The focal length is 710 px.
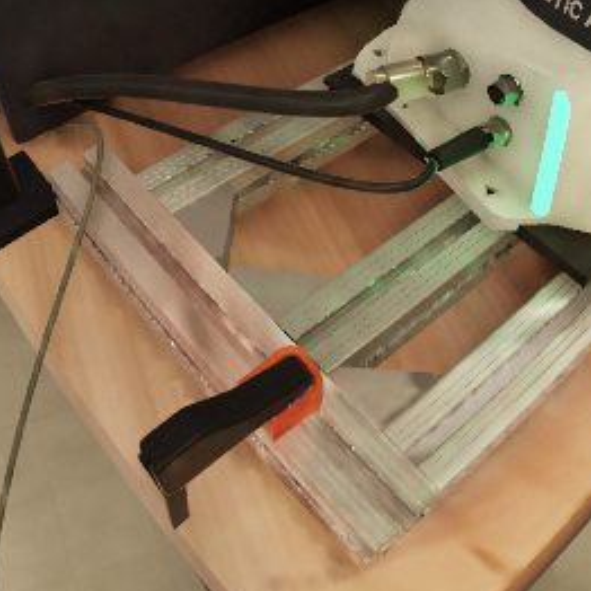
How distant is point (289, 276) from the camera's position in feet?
1.146

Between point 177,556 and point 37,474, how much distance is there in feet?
0.949

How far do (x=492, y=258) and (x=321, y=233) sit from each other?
0.326 feet

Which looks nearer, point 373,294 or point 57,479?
point 373,294

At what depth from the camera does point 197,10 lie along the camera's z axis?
0.468 m

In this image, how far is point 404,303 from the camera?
338 mm

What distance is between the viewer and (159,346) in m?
0.366

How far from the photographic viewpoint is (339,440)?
308 mm

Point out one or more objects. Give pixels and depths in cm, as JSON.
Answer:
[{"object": "thick black cord", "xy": [181, 95], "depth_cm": 38.2}, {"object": "thin black cord", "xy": [429, 172], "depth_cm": 34.0}]

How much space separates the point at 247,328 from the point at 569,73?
0.630 feet

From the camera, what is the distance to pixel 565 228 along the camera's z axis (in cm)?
35.7

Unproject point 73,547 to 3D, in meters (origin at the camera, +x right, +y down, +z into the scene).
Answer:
(-0.366, 0.416, 1.084)

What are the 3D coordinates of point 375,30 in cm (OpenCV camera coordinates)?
(6.3, -20.7, 52.7)

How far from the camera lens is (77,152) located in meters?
0.447

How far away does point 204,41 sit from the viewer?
491mm

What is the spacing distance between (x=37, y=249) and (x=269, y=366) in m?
0.185

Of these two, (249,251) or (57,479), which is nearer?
(249,251)
